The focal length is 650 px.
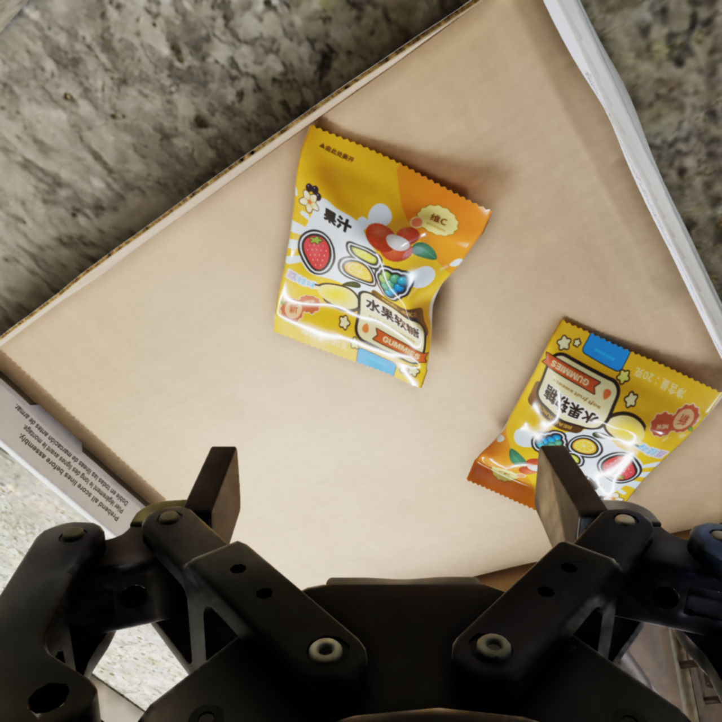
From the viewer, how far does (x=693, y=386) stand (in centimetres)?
31.4

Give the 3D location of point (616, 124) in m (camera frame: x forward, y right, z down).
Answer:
(0.225, 0.089, -0.083)

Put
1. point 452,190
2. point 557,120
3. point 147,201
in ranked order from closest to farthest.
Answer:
point 557,120 → point 452,190 → point 147,201

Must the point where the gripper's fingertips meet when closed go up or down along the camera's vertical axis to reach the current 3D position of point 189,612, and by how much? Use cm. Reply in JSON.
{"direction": "down", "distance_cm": 1.9}

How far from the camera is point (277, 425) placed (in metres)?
0.405

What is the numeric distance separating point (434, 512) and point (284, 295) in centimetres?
18.4

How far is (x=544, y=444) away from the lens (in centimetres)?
34.0

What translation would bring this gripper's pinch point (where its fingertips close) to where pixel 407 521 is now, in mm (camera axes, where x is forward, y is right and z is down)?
(236, 23, 79)

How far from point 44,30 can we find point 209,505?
24.9cm

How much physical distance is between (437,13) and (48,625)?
0.243 meters

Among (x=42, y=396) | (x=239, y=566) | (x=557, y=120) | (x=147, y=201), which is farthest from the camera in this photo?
(x=42, y=396)

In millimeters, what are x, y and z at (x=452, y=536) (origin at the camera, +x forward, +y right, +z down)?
(435, 62, 118)

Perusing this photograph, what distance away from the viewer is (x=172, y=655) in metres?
0.642

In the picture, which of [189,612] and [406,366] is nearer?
[189,612]

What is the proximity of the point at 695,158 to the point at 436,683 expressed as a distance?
0.803ft

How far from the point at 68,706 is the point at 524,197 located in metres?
0.253

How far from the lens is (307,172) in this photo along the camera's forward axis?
0.287m

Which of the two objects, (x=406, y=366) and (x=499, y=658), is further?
(x=406, y=366)

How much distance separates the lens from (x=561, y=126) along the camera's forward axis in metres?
0.262

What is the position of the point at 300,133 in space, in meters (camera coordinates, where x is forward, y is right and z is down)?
(0.287, -0.027, -0.101)

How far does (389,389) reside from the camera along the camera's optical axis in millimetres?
367

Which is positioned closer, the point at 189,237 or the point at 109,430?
the point at 189,237

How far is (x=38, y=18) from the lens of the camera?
28.4cm

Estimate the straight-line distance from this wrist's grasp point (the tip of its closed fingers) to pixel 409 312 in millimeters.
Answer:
119

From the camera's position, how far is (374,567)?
1.559 feet

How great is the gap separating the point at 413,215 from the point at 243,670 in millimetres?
217

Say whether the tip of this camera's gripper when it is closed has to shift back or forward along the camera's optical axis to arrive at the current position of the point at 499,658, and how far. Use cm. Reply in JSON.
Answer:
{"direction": "back", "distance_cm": 10.4}
